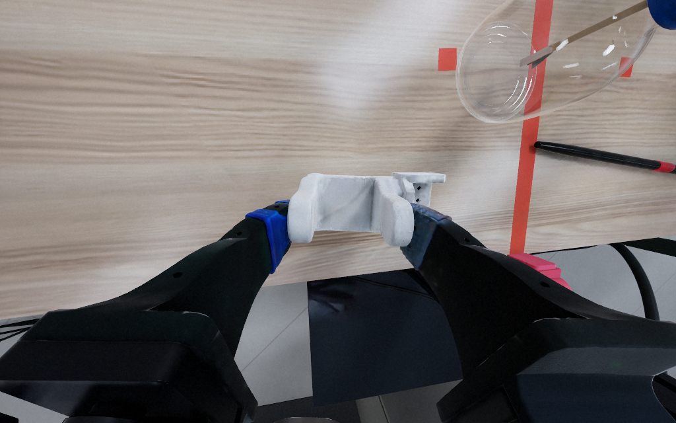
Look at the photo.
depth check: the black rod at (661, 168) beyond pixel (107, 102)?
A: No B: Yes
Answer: B
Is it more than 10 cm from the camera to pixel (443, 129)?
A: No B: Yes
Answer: B
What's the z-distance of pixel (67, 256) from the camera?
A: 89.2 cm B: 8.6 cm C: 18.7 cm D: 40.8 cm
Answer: C
